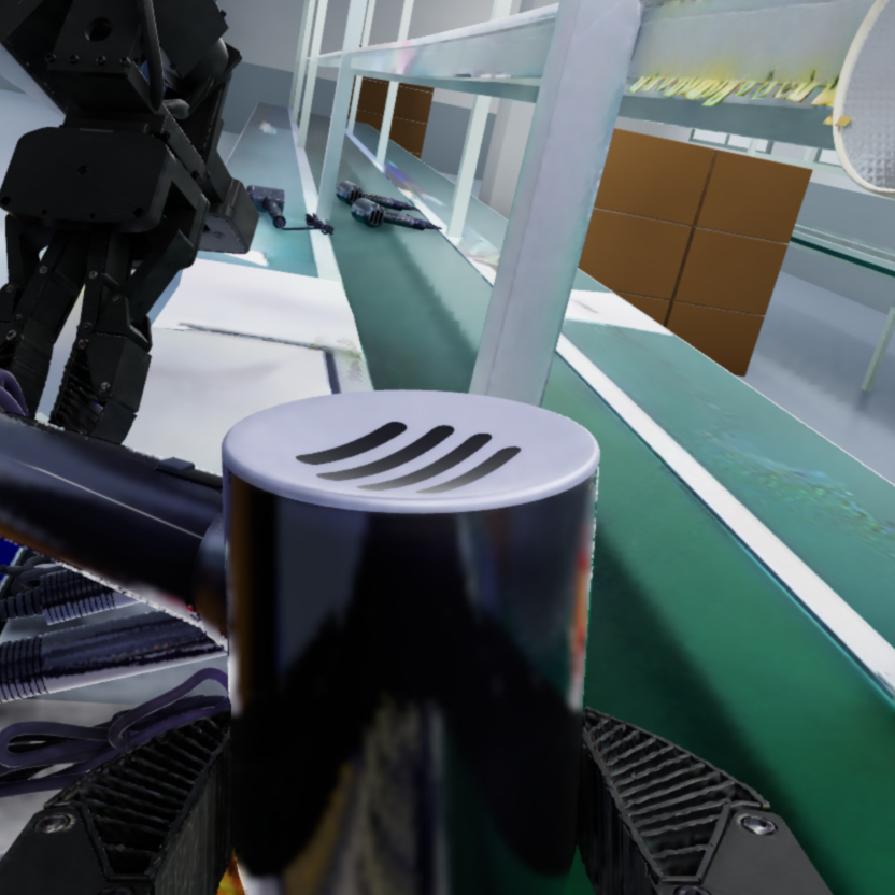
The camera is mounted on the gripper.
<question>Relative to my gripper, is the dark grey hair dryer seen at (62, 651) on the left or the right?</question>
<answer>left</answer>
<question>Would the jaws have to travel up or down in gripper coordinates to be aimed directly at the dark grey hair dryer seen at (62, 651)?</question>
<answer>down</answer>
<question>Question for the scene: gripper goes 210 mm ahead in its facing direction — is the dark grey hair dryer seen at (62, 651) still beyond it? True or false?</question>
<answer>true</answer>
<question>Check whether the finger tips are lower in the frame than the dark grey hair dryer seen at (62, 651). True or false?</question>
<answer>true</answer>
